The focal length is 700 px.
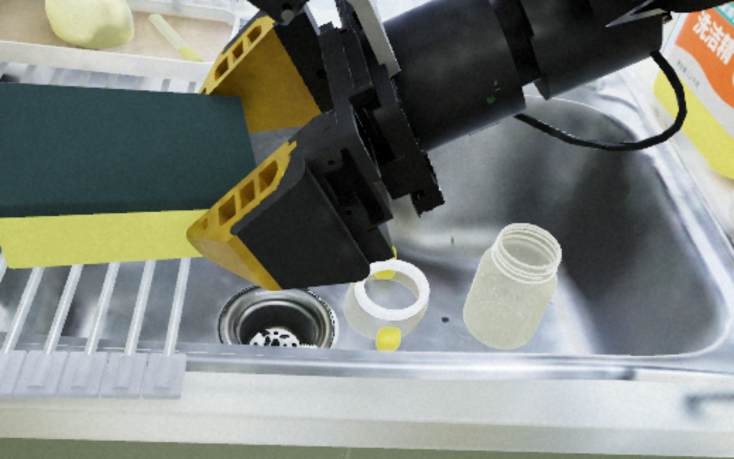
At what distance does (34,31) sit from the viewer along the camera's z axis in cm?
57.3

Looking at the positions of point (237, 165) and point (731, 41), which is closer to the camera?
point (237, 165)

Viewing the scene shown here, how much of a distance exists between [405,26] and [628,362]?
0.28 metres

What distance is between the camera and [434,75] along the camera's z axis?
0.876 feet

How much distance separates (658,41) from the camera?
26.7cm

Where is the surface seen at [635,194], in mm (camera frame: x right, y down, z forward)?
(245, -32, 623)

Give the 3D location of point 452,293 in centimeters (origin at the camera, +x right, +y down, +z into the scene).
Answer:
(9.0, 6.7, 73.0)

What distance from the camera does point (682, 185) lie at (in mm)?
590

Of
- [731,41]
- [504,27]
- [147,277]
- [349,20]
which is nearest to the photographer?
[504,27]

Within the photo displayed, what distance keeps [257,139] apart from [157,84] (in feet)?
0.38

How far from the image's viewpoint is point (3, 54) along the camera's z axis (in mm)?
548

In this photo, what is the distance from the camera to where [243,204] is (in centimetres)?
26.2

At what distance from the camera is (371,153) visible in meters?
0.26

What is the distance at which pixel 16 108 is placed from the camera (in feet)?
0.99

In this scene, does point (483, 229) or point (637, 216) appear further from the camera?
point (483, 229)

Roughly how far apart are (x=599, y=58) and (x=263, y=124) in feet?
0.53

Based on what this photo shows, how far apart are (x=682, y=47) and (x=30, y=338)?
58.7cm
